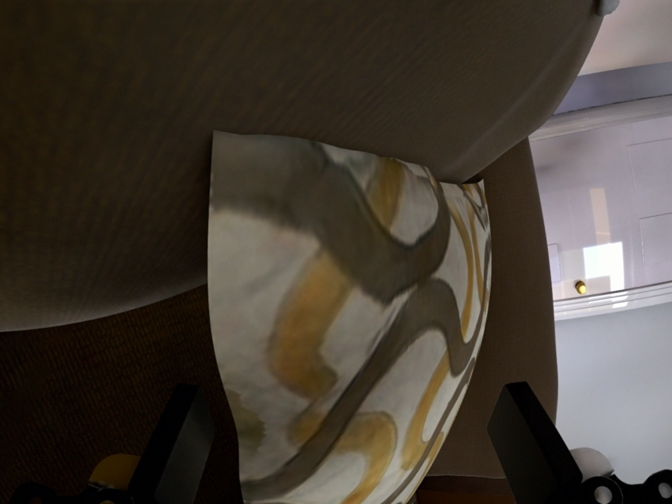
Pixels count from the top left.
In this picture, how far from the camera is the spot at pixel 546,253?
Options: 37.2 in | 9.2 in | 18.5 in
18.5 in
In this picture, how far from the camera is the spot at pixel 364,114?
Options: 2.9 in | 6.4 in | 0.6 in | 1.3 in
2.9 in
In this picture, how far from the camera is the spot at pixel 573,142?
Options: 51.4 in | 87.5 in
51.4 in
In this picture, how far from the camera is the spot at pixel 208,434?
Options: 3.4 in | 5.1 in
3.4 in
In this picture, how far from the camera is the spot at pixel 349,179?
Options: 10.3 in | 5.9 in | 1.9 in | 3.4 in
3.4 in
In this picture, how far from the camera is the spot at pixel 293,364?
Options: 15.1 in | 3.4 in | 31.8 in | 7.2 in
3.4 in
